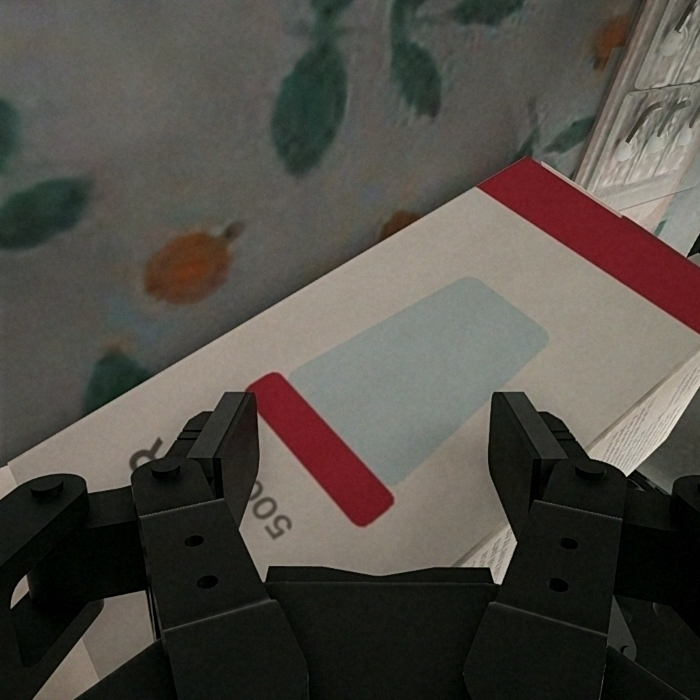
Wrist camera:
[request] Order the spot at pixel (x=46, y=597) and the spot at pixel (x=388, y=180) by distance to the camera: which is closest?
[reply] the spot at pixel (x=46, y=597)
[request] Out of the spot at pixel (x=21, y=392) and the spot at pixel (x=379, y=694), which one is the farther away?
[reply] the spot at pixel (x=21, y=392)
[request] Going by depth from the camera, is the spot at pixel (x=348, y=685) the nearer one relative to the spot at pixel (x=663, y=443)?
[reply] yes
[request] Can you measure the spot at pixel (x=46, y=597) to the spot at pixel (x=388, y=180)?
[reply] about 6.0 in
